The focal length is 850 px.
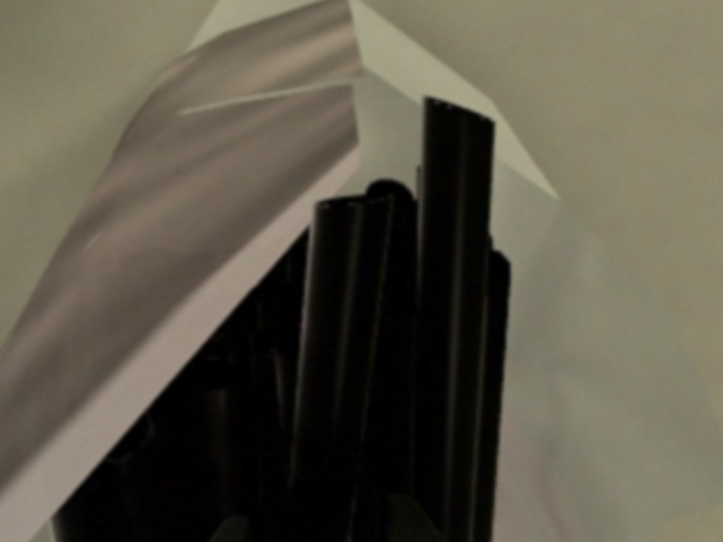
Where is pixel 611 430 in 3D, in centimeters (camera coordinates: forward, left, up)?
(11.0, -3.2, -2.0)

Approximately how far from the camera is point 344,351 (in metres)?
0.097

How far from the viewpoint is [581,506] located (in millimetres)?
160

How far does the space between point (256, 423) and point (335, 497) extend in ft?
0.067

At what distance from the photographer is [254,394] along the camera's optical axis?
12.1cm

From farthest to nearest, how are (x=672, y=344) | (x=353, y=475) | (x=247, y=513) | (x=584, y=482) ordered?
(x=584, y=482), (x=247, y=513), (x=353, y=475), (x=672, y=344)

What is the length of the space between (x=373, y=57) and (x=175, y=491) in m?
0.069

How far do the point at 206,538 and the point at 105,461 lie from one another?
0.027 m

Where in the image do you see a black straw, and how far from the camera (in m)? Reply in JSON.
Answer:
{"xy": [328, 493], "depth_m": 0.107}

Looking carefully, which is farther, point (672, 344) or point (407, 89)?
point (407, 89)

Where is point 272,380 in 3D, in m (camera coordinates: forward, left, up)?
(0.117, 0.012, -0.015)

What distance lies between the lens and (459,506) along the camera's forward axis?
12.1cm

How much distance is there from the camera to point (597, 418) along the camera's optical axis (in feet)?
0.366

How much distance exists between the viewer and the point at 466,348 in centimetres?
10.9

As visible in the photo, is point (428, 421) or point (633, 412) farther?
point (428, 421)

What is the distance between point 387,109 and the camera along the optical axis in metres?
0.147

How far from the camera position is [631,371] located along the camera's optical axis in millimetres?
91

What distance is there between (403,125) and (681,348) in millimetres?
79
